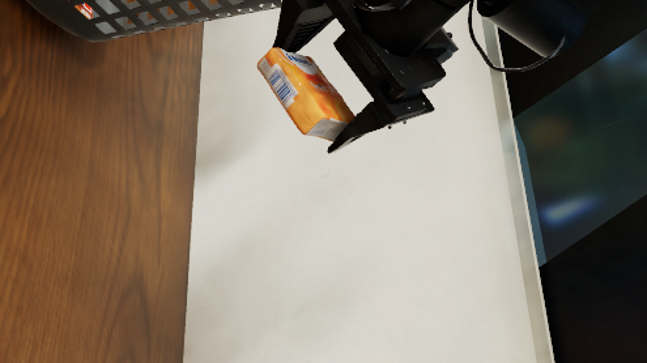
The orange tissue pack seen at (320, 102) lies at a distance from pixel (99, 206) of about 39.3 cm.
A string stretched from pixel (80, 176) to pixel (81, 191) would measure 1.5 cm.
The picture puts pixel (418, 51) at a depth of 82.8 cm.
